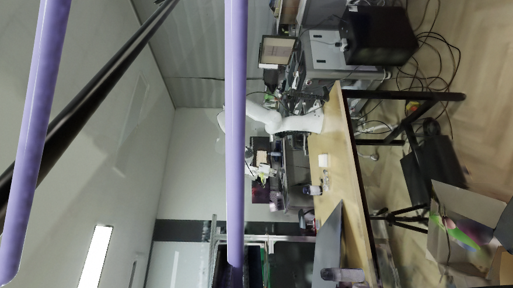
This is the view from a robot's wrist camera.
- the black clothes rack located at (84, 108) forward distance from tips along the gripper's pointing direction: 5 inches
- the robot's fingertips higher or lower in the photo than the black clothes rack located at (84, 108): lower
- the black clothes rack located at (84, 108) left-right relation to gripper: left
